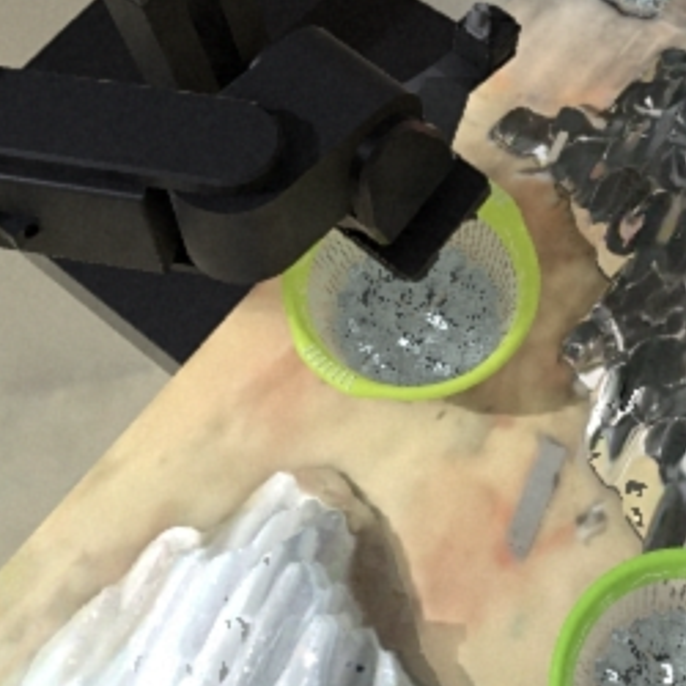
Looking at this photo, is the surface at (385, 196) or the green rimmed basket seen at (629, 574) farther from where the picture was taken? The more distant is the green rimmed basket seen at (629, 574).
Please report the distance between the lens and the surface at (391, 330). It's roughly 75.8 centimetres from the lens.
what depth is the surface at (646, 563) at Around 62.5 centimetres.
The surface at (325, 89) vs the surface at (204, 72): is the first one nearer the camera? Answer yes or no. yes
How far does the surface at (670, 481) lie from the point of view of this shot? It's about 68.8 centimetres away.
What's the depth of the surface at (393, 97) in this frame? Approximately 47.7 centimetres.
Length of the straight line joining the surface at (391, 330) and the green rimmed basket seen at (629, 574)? Looks like 22.3 centimetres.
